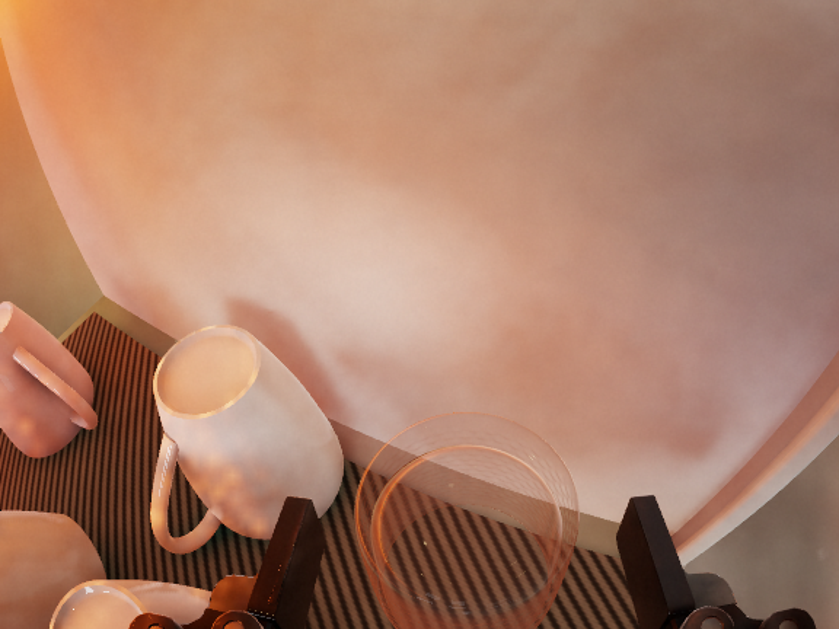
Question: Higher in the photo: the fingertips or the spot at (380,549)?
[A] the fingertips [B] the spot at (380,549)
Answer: [A]

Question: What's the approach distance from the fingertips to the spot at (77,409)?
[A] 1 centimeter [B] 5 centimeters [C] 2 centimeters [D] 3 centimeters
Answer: [B]

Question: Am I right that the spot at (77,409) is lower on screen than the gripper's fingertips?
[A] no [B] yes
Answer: [A]

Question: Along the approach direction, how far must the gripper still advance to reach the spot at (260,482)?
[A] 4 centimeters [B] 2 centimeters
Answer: [B]

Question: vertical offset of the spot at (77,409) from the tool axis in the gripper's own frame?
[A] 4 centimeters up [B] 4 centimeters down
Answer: [B]

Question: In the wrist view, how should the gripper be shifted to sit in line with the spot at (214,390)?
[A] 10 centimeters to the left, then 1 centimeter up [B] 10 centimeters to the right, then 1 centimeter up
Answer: [A]

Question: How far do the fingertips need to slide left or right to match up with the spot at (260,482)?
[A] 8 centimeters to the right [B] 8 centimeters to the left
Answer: [B]

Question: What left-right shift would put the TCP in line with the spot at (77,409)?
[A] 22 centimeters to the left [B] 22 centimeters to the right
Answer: [A]

